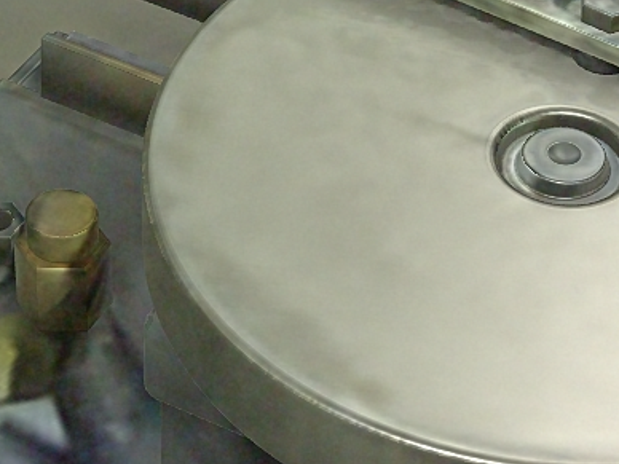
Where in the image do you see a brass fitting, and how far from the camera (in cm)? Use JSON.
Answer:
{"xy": [61, 251], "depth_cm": 77.3}

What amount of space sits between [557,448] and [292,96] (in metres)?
0.124

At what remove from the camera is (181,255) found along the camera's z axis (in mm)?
605

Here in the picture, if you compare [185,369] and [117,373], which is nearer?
[185,369]

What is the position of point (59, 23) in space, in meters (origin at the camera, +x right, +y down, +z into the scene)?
(-0.183, -0.153, 1.995)

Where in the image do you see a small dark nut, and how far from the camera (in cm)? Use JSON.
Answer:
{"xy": [0, 212], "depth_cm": 82.0}

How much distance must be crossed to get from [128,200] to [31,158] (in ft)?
0.118

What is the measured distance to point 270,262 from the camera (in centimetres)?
60.5

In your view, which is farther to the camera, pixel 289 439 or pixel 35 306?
pixel 35 306

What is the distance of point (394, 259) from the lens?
1.991 feet

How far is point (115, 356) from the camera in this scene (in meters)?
0.789

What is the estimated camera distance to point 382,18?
2.196 feet

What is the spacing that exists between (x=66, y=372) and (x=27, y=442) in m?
0.029

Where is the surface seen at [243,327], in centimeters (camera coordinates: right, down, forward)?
(-1.4, 2.1, 58.9)

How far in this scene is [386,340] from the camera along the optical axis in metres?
0.588

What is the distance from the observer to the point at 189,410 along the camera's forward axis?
0.647 m

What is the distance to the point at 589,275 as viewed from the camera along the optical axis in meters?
0.605

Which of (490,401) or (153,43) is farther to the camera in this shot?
(153,43)

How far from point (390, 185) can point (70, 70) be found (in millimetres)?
256
